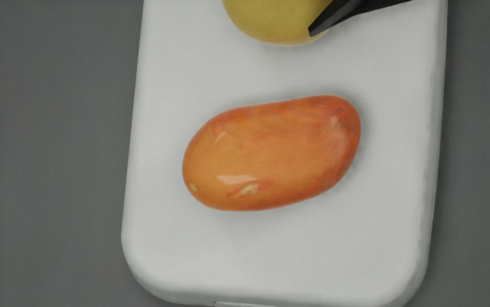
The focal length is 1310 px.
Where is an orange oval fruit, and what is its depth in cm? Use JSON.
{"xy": [240, 179], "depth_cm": 73.6}
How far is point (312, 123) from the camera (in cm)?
74.0
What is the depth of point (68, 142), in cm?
89.9
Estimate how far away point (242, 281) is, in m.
0.789
